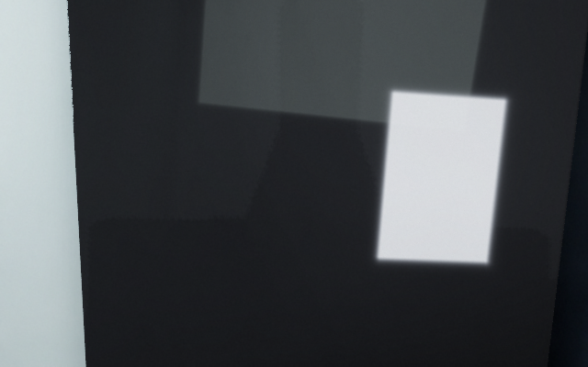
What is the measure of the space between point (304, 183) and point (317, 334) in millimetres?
25

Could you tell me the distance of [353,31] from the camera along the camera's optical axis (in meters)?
0.087

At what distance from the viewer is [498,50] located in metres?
0.087

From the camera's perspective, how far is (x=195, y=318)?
9.8cm

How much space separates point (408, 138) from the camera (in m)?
0.090

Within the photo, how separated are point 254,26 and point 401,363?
57 millimetres

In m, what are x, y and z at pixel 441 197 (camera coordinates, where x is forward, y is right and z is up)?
(0.092, 0.022, -0.002)

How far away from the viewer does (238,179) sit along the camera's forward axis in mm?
93

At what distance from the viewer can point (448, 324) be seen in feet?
0.315

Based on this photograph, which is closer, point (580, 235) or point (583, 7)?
point (583, 7)

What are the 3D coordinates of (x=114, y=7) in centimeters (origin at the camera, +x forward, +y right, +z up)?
(8.8, -2.6, 2.5)

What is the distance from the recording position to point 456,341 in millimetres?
97

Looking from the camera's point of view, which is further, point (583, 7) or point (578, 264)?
point (578, 264)

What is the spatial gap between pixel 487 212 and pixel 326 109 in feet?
0.093

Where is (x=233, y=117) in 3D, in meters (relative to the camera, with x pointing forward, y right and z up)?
(0.091, -0.009, 0.010)

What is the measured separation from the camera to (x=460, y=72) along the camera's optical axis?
0.088m

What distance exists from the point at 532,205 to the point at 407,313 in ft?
0.082

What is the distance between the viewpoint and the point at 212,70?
0.089m

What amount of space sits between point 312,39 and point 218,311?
0.044 m
